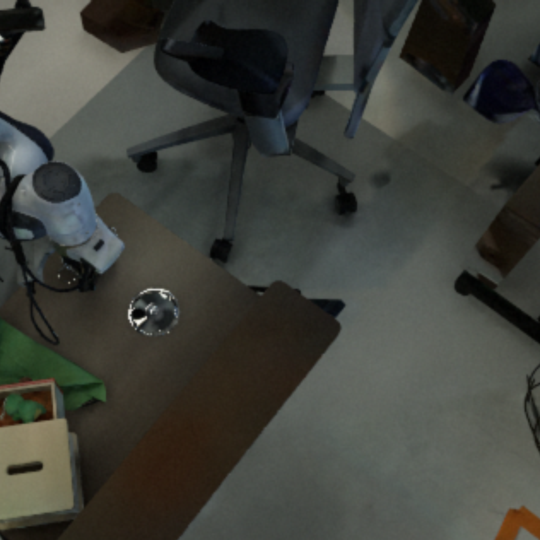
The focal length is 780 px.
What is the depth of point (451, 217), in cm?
236.0
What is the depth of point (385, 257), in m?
2.312
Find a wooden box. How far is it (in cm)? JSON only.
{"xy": [50, 445], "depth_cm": 128.0}
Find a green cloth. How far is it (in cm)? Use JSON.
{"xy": [4, 354], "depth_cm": 142.7}
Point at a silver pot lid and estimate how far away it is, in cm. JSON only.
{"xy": [151, 313], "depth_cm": 146.8}
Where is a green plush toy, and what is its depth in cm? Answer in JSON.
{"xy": [33, 412], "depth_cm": 130.5}
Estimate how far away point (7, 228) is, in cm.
116.8
